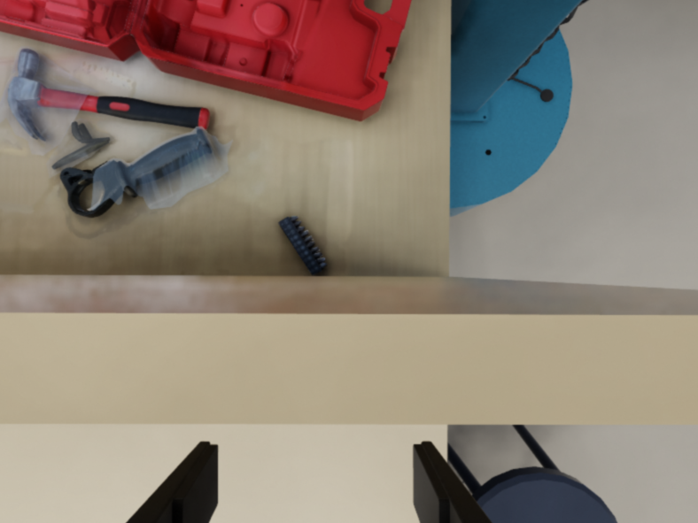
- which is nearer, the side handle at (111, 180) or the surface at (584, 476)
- the side handle at (111, 180)
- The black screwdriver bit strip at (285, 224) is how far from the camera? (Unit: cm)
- 51 cm
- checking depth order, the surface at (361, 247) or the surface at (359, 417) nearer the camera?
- the surface at (359, 417)
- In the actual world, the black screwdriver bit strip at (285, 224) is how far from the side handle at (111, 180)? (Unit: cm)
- 20 cm
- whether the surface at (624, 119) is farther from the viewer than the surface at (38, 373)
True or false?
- true
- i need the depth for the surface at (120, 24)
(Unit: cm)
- 51 cm
